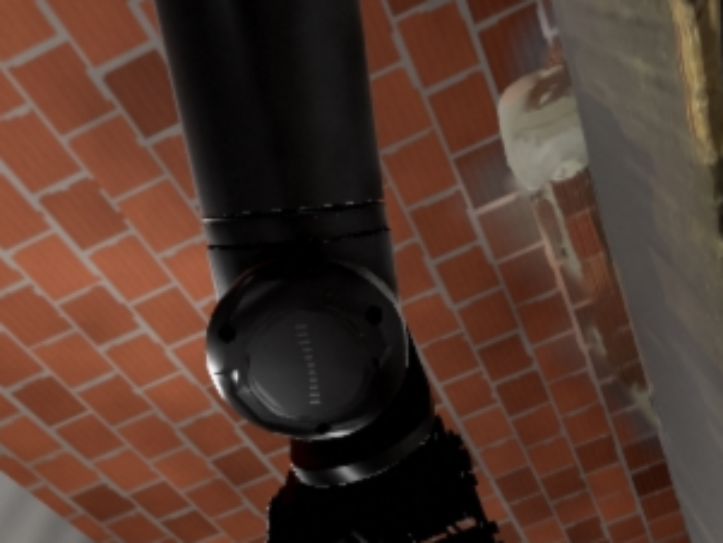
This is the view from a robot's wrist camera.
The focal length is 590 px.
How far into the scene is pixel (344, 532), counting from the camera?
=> 26.6 cm
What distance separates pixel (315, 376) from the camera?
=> 22.3 cm
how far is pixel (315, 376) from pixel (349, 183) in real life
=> 7.4 cm
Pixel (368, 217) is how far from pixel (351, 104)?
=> 4.1 cm
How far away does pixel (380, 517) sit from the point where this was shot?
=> 26.5 cm
